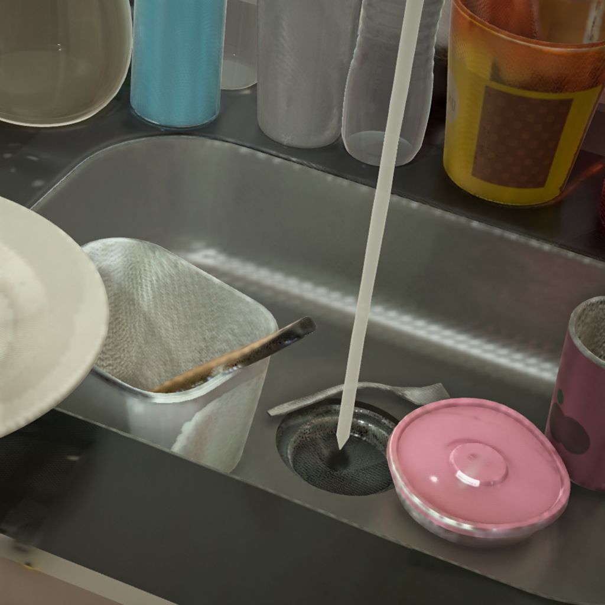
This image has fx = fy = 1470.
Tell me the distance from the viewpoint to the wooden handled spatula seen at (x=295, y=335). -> 0.753 m
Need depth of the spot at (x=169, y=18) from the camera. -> 0.978 m
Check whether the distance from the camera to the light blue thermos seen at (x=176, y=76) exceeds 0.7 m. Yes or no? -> yes
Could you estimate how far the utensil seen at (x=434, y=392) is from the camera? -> 0.982 m
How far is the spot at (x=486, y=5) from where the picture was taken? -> 1.003 m
